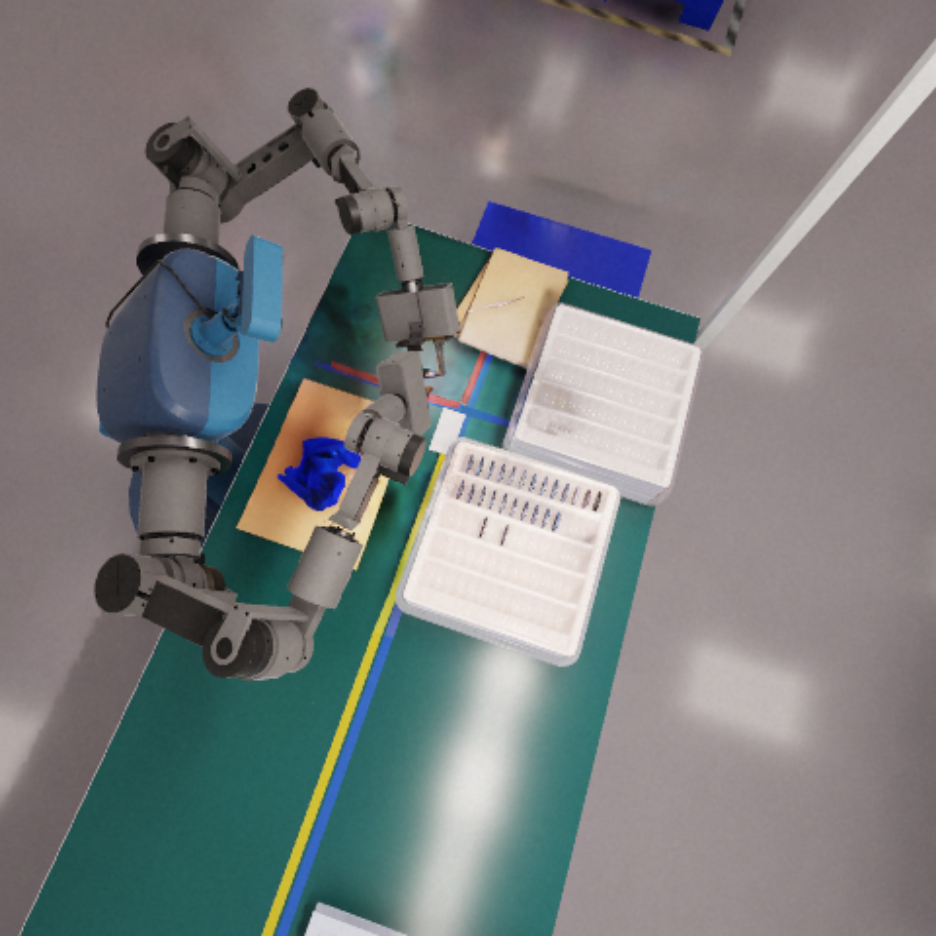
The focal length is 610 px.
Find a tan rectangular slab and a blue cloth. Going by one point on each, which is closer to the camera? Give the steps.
Tan rectangular slab: at (515, 272), depth ~ 139.6 cm
Blue cloth: at (320, 470), depth ~ 119.9 cm
Depths: 119.9 < 139.6
Closer to the camera: blue cloth
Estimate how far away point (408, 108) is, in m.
2.55
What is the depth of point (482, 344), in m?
1.34
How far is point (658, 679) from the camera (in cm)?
191.0
